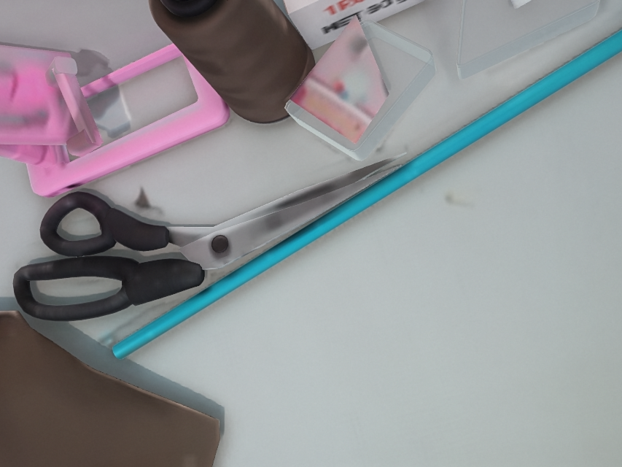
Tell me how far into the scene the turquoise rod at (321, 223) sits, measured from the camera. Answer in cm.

36.2

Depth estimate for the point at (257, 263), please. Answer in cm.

36.9

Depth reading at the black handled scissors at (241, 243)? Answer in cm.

37.4

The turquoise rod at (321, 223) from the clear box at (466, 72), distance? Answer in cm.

11.0

